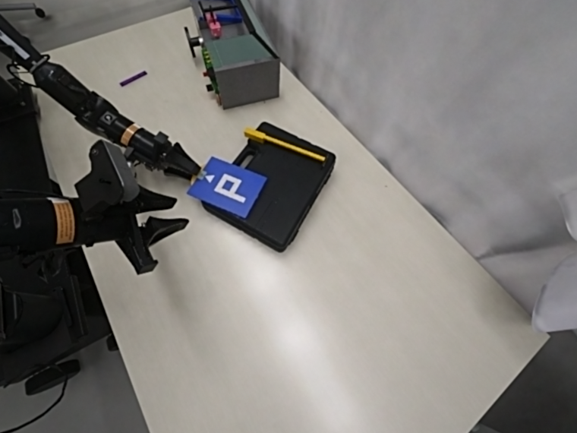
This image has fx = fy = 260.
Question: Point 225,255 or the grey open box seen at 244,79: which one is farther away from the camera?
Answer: grey open box seen at 244,79

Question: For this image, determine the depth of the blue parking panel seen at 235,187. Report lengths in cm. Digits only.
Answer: 55.1

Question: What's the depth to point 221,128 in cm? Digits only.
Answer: 69.1

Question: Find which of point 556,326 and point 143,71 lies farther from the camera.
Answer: point 143,71

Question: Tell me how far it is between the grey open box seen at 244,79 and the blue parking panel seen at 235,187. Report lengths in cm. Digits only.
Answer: 31.0

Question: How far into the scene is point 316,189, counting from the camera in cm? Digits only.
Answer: 57.2

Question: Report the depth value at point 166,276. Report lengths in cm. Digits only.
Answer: 53.5

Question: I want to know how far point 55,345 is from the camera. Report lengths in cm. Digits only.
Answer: 43.6

